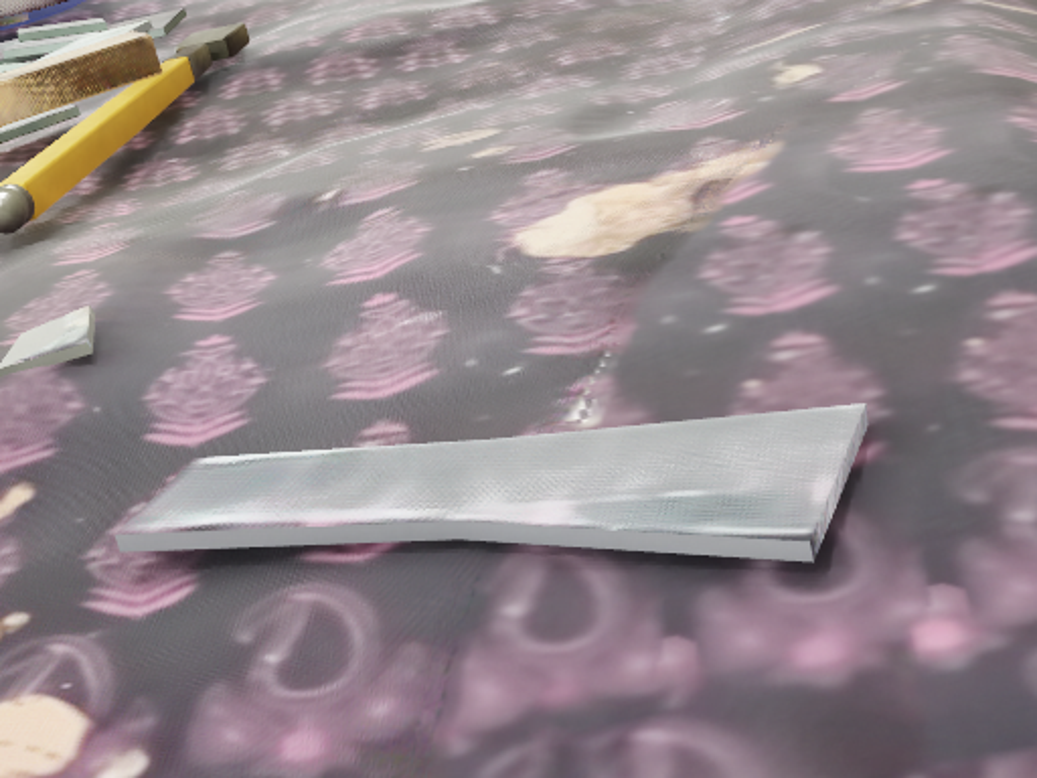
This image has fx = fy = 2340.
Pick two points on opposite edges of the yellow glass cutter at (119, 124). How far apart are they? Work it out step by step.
Real size: about 1.2 cm
Edges: (103, 104), (131, 139)
Size in pixels = sqrt((131 - 103)^2 + (139 - 104)^2) = 45 px
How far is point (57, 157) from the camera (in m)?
0.54
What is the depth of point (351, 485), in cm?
32.8
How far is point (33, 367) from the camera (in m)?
0.41
